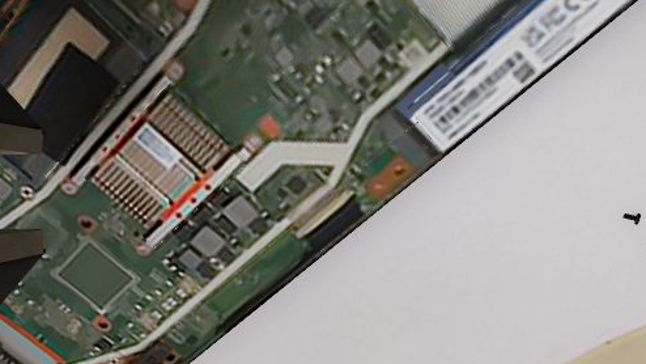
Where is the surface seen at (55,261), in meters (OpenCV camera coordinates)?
(-0.103, 0.030, 0.236)

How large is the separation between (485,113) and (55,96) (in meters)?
0.14

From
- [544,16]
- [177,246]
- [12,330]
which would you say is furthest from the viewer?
[12,330]

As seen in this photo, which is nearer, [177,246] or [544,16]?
[544,16]

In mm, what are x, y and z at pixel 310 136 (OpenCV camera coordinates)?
(-4, -15, 205)

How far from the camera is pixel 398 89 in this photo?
196 mm

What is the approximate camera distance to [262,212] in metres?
0.22

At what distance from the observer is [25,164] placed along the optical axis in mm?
216

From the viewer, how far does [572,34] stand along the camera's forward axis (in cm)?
18.2

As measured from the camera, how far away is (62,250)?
23.4 centimetres

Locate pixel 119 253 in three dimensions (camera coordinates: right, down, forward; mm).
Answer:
(-76, 27, 232)

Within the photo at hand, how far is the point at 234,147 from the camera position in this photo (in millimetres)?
209

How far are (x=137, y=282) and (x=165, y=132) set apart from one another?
66mm

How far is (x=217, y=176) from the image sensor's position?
0.21 metres

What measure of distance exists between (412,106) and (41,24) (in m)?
0.12

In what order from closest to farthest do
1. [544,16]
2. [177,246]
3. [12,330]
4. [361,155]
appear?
[544,16] < [361,155] < [177,246] < [12,330]

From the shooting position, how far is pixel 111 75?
0.654 ft

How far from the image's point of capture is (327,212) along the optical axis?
0.22 m

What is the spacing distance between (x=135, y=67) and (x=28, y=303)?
114mm

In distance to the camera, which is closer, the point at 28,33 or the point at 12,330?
the point at 28,33

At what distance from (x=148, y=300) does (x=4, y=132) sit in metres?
0.12

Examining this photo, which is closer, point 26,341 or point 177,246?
point 177,246

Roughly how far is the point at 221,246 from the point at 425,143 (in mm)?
82
